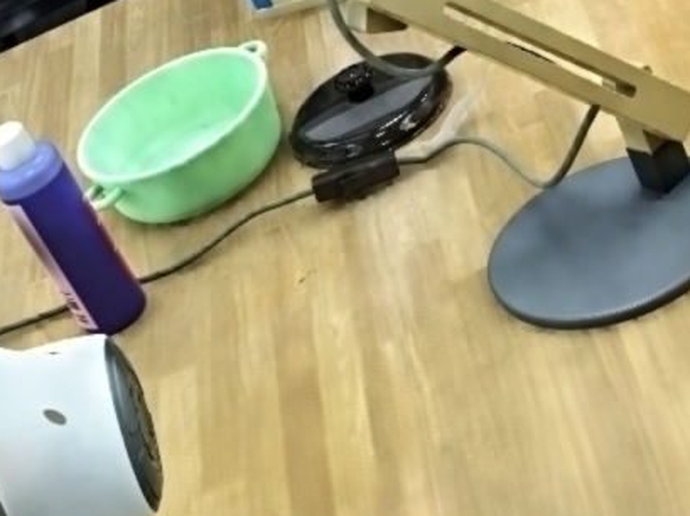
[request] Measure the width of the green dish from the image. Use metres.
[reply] I'd put it at 0.15 m.
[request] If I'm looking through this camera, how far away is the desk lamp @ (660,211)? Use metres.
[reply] It's about 1.06 m away.
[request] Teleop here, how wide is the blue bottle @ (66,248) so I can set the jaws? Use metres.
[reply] It measures about 0.05 m.
